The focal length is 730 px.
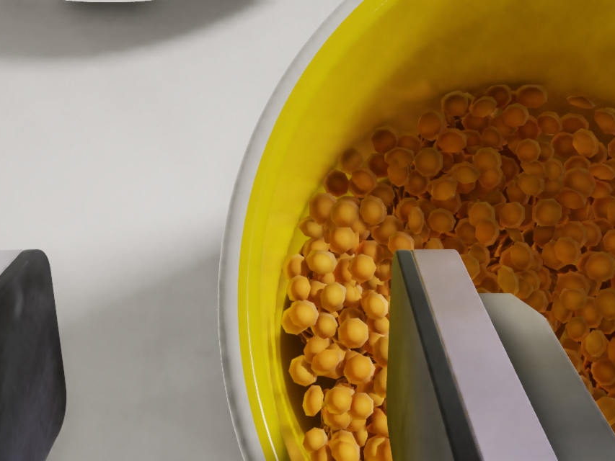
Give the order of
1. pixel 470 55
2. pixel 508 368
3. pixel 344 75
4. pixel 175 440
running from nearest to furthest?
pixel 508 368 < pixel 344 75 < pixel 470 55 < pixel 175 440

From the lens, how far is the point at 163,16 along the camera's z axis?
173 millimetres

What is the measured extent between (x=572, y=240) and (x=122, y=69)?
4.36 inches

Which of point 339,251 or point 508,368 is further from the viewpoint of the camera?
point 339,251

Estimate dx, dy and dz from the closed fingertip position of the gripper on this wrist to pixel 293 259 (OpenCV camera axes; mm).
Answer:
(7, -7, 27)

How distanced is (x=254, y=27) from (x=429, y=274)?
4.70 inches

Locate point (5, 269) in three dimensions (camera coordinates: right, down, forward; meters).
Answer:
(-0.029, 0.004, 0.069)

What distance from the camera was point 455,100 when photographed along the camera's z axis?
112 mm

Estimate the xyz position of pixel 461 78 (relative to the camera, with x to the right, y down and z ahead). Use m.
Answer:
(0.023, -0.022, 0.108)

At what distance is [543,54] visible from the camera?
103mm

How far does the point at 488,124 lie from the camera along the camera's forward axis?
0.370 ft

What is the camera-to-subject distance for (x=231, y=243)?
6.4 centimetres

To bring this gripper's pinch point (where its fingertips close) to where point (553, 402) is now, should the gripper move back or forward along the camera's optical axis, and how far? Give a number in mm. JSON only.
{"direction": "back", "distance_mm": 24}

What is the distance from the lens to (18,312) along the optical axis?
68 mm

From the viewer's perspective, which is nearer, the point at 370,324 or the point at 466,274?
the point at 466,274

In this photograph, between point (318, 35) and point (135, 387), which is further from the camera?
point (135, 387)

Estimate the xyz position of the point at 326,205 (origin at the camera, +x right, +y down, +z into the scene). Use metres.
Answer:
(0.003, -0.004, 0.109)

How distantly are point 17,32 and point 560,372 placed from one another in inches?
6.07

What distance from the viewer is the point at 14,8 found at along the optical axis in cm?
17.3

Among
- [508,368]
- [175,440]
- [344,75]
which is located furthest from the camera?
[175,440]

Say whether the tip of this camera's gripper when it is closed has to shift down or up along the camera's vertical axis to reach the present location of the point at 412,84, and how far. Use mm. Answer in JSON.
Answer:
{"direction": "up", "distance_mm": 31}

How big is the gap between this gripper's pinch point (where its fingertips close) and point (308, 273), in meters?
0.028

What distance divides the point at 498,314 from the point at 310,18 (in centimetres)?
12.1

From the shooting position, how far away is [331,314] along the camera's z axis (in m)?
0.107

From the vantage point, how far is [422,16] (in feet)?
0.261

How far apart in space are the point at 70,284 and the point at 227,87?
2.25 inches
